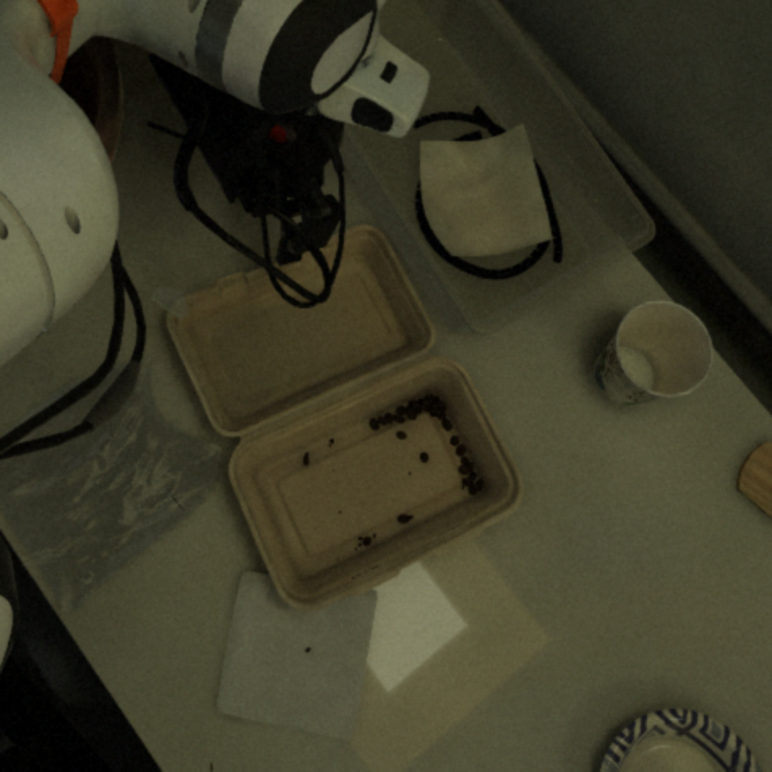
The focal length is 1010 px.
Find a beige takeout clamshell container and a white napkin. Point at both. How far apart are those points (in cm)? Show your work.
Beige takeout clamshell container: at (266, 385), depth ≈ 94.6 cm
White napkin: at (474, 221), depth ≈ 102.1 cm
Offset in the image plane ≈ 25.8 cm
Depth offset = 102.1 − 94.6 = 7.5 cm
Total distance = √(offset in the image plane² + depth offset²) = √(25.8² + 7.5²) = 26.9 cm
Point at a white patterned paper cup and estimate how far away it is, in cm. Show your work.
Pixel: (672, 349)
Opposite edges: (641, 303), (659, 398)
Apparent size = √((659 − 641)² + (398 − 303)²) = 97 px
Physical size ≈ 8.6 cm
Distance from the camera = focal length × physical size ÷ apparent size = 1010 × 8.6 ÷ 97 = 89.5 cm
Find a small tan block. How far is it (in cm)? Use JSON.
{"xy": [767, 488], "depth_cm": 96.9}
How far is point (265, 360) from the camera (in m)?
0.955
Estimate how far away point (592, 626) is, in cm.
92.5
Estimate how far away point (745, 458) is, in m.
0.984
